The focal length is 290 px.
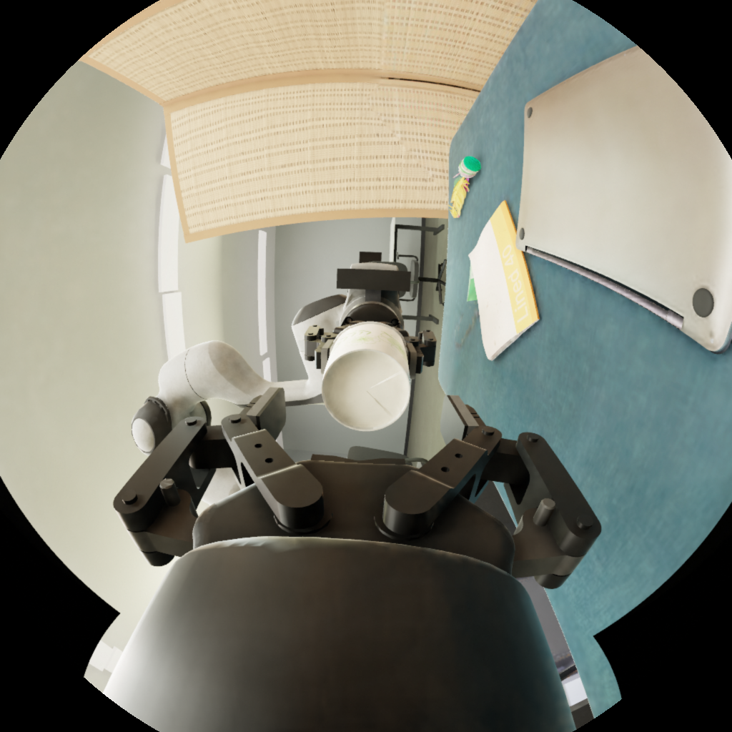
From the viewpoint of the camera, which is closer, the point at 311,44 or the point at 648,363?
the point at 648,363

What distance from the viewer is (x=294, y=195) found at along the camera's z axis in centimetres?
86.6

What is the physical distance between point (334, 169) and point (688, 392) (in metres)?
1.01

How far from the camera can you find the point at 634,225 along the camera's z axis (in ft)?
0.40

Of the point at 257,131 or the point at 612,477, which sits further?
the point at 257,131

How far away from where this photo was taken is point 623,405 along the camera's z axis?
6.25 inches

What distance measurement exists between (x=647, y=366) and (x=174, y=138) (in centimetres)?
134.4

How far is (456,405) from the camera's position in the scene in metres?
0.13

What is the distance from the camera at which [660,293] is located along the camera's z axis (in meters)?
0.11

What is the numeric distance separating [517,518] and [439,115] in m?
1.04

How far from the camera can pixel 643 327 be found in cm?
13.9

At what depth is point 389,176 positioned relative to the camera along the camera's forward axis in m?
0.81

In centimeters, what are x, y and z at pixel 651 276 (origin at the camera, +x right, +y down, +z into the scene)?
(18.5, -5.8, 11.6)

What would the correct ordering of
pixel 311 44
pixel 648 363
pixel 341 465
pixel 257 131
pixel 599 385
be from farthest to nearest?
pixel 257 131, pixel 311 44, pixel 599 385, pixel 648 363, pixel 341 465

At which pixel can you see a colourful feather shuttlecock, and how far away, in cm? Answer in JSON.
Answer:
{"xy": [465, 171], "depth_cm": 44.9}

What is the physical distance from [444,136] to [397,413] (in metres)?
0.96

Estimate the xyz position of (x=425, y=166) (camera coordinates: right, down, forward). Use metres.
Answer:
(0.195, -0.654, 0.778)

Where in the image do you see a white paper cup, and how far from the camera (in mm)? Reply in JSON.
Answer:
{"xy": [357, 402], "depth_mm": 176}

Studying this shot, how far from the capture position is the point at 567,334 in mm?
240
